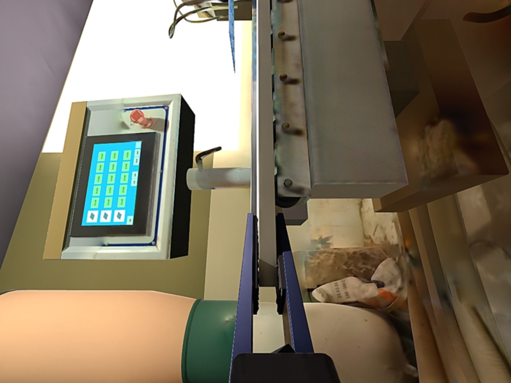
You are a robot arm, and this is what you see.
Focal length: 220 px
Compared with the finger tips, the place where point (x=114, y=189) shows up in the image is higher.
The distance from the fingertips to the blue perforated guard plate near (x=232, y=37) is 38.6 centimeters.
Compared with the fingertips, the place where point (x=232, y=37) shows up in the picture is higher.
